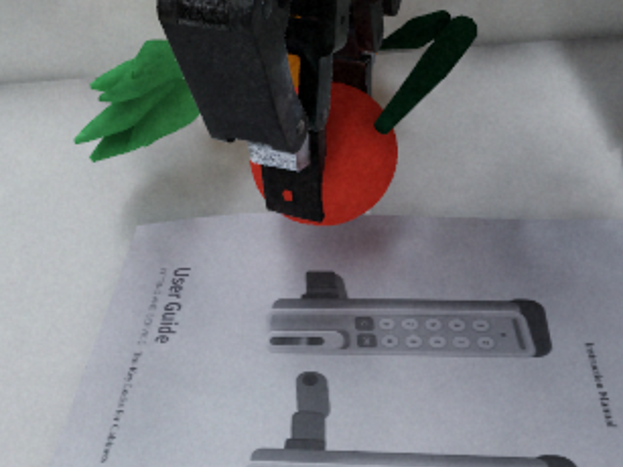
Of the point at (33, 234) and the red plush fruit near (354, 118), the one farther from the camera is the point at (33, 234).
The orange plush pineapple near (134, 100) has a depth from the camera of 333 millimeters.
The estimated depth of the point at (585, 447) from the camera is 259 millimeters.
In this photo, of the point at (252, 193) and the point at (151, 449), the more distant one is the point at (252, 193).
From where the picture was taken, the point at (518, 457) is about 258 millimeters away.
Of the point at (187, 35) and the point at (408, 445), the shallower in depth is the point at (187, 35).
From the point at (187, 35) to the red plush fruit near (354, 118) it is 87 millimeters.
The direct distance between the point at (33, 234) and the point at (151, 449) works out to 135 millimeters.
